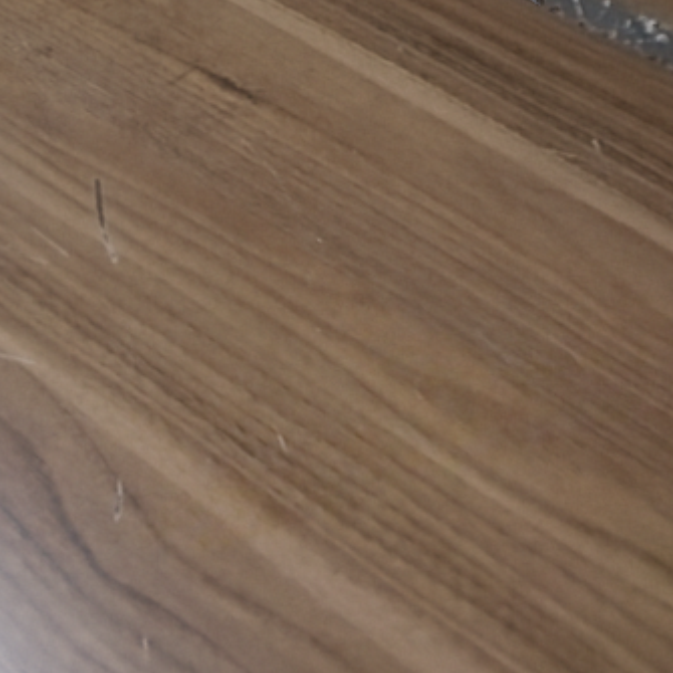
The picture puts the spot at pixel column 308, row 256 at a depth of 12.9 in.
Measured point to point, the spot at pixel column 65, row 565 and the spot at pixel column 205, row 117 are 7.0 in apart.
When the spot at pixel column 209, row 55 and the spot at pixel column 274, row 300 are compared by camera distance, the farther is the spot at pixel column 209, row 55.
